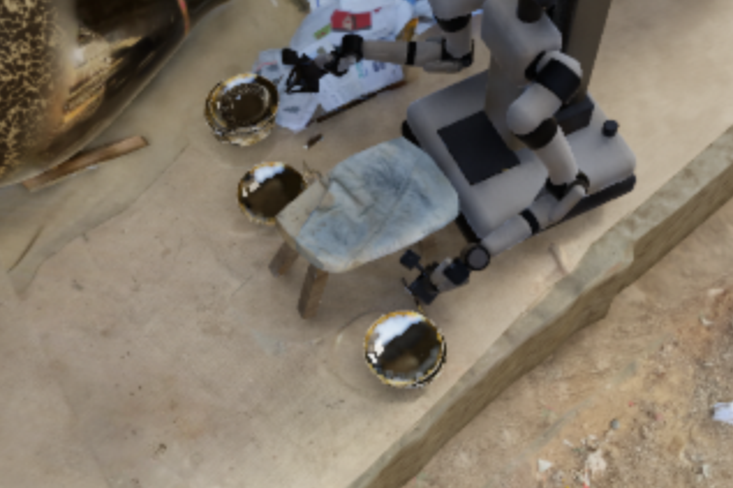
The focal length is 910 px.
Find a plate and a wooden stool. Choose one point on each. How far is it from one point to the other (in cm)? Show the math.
Plate: at (417, 336), depth: about 242.4 cm
Wooden stool: at (283, 218), depth: about 229.5 cm
Difference in the image plane: about 46.0 cm
Depth difference = 242.4 - 229.5 = 12.9 cm
Distance = sqrt(difference in the image plane^2 + depth difference^2) = sqrt(46.0^2 + 12.9^2) = 47.8 cm
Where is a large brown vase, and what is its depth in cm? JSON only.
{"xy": [63, 24], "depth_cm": 244.0}
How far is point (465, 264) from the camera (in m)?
2.263
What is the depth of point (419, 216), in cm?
232.3
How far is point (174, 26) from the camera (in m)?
2.734
